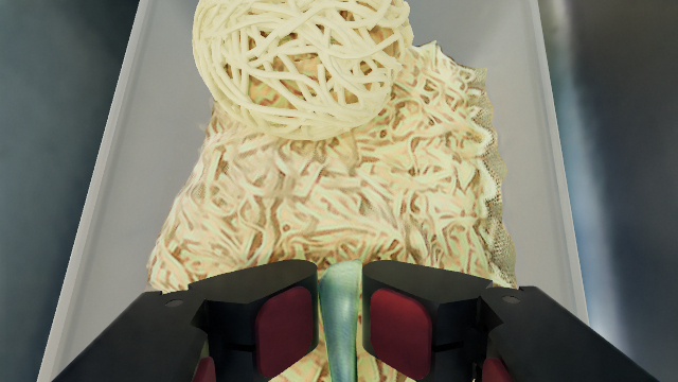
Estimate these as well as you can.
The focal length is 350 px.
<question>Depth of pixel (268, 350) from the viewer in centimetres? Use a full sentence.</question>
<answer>The camera's distance to pixel (268, 350) comes out to 13.9 cm.</answer>
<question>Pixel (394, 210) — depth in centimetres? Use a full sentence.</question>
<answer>The camera is separated from pixel (394, 210) by 22.0 cm.</answer>
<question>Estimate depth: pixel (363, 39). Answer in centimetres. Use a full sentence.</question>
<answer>From the lens, pixel (363, 39) is about 20.2 cm away.</answer>
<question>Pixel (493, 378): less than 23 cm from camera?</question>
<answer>Yes.</answer>
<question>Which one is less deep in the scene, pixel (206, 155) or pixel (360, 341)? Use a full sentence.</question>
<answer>In the depth comparison of pixel (206, 155) and pixel (360, 341), the closer one is pixel (360, 341).</answer>
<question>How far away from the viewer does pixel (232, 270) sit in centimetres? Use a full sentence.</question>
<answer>The depth of pixel (232, 270) is 19.6 cm.</answer>
